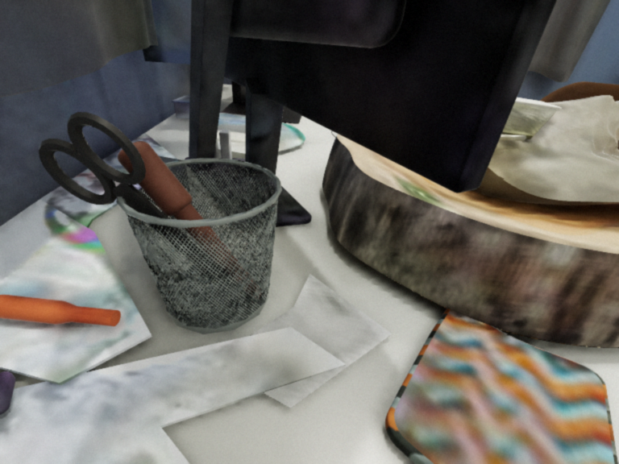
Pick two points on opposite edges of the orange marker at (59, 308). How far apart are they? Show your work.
Physical span ≈ 1.3 cm
Opposite edges: (58, 324), (61, 300)
Span in the image = √((61 − 58)² + (324 − 300)²) = 24 px
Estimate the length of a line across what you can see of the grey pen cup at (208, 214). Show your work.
Physical span ≈ 11.1 cm
Opposite edges: (183, 159), (255, 316)
Span in the image = √((255 − 183)² + (316 − 159)²) = 173 px
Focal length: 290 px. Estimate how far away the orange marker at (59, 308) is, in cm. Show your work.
Depth = focal length × physical span / span in the image = 290 × 1.3 / 24 = 15.7 cm
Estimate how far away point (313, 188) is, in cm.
36.6
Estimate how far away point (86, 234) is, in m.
0.24
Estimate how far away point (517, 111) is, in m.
0.21
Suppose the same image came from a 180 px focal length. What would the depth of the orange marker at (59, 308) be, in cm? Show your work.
Depth = focal length × physical span / span in the image = 180 × 1.3 / 24 = 9.8 cm
